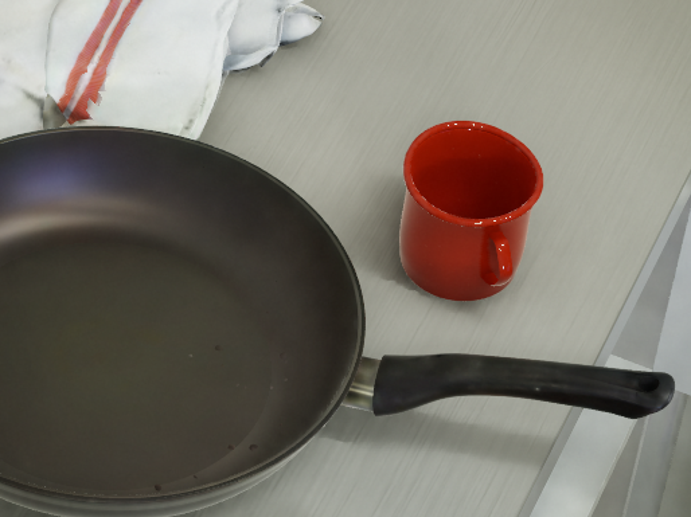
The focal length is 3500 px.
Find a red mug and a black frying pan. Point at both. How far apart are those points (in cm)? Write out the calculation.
Red mug: at (465, 254), depth ≈ 221.4 cm
Black frying pan: at (182, 279), depth ≈ 222.9 cm
Difference in the image plane ≈ 18.1 cm
Depth difference = 222.9 - 221.4 = 1.5 cm
Straight-line distance = √(difference in the image plane² + depth difference²) = √(18.1² + 1.5²) = 18.2 cm
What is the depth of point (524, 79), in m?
2.401
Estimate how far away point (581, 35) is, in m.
2.439
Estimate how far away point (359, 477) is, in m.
2.141
